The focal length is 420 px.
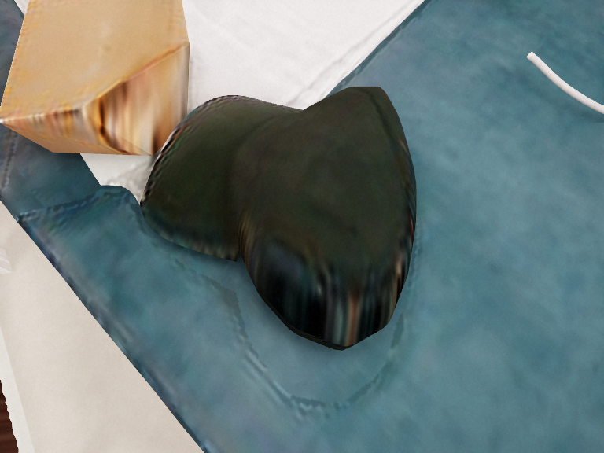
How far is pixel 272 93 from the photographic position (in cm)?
39.3

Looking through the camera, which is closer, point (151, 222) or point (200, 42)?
point (151, 222)

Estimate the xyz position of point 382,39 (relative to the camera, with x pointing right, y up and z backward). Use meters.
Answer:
(0.081, 0.188, -0.418)

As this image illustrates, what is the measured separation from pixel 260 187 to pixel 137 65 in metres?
0.15

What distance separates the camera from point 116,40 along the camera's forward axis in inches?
13.51

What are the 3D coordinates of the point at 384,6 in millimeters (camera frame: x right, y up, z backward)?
(87, 229, -434)

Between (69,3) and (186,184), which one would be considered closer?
(186,184)

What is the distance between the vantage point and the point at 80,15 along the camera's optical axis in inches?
13.84

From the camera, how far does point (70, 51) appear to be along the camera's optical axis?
1.106 ft

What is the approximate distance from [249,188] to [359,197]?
0.09 m

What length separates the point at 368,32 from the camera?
42.1cm

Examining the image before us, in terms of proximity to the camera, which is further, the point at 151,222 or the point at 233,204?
the point at 151,222

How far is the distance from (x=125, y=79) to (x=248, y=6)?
173mm

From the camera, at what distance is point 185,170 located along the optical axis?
13.35 inches

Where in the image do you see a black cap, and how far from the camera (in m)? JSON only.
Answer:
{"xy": [268, 180], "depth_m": 0.289}

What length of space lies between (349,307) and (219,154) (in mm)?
161

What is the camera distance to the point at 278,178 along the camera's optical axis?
0.935 ft

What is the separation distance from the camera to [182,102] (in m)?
0.37
